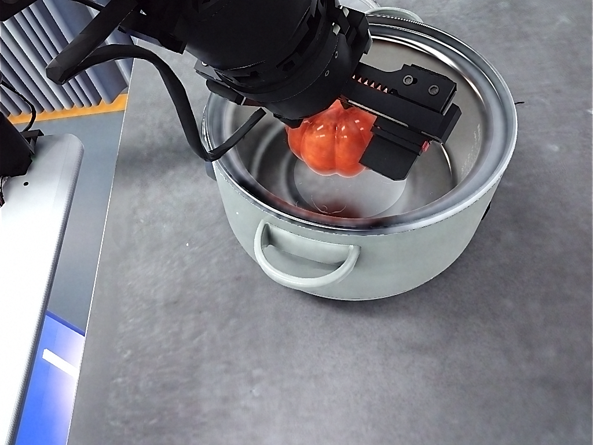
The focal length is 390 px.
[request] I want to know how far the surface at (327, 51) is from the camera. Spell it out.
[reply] one hundred sixty-six millimetres
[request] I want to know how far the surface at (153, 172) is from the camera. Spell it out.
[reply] four hundred sixty millimetres
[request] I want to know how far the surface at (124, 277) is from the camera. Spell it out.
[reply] three hundred ninety-one millimetres
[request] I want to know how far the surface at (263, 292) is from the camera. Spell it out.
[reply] three hundred seventy-three millimetres
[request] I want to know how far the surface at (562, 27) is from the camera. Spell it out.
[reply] five hundred fifty-three millimetres
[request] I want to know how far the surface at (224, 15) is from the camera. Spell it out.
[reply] one hundred nineteen millimetres
